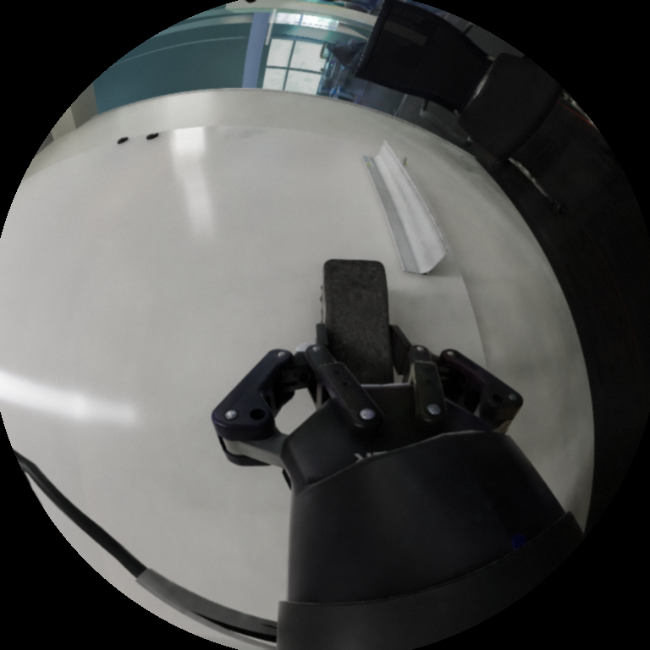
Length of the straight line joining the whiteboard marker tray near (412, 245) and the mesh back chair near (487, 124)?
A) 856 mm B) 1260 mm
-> A
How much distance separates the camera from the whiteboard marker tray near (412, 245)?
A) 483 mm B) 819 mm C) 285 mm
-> C
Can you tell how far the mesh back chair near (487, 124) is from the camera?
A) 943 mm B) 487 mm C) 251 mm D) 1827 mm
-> B
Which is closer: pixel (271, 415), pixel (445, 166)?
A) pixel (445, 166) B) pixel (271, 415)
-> B
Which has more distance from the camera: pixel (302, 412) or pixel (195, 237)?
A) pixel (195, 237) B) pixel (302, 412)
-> A
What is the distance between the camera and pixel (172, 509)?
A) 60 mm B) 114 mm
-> B
